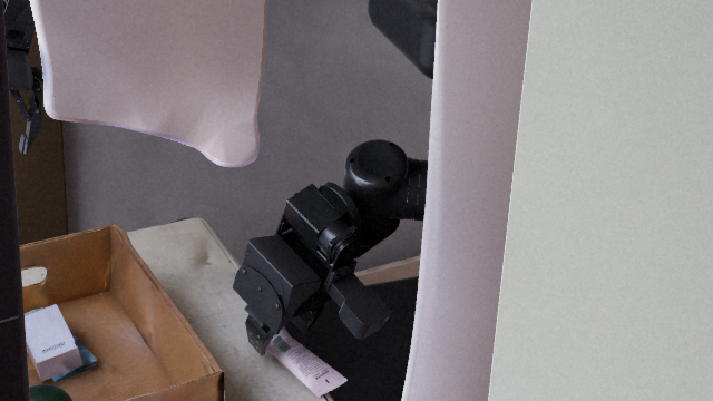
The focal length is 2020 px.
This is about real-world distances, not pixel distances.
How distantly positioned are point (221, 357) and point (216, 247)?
245 millimetres

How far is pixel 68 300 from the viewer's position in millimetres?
2678

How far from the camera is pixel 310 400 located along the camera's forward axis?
2533 millimetres

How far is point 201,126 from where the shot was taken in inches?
73.54

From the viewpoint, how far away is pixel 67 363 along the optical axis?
8.297 feet

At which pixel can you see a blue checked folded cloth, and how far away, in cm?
(88,364), 254.8 cm

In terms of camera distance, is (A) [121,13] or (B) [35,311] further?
(B) [35,311]

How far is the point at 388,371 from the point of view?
2.920 meters

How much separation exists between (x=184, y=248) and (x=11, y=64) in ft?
1.386

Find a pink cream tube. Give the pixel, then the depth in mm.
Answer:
(316, 382), 2549 mm

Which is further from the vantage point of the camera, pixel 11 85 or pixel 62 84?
pixel 11 85

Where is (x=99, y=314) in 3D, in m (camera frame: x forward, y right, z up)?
(2.657, -0.338, -0.150)

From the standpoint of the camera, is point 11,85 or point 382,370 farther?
point 382,370

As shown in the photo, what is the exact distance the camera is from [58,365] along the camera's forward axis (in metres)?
2.525

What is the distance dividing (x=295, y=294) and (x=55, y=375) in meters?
0.342

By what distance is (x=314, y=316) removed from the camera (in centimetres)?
258.6

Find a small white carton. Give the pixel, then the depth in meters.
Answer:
(42, 324), 2.559 meters

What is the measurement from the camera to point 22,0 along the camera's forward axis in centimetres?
246.9

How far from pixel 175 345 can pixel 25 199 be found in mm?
562

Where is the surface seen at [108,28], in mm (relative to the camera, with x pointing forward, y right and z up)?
(1787, -219, 152)
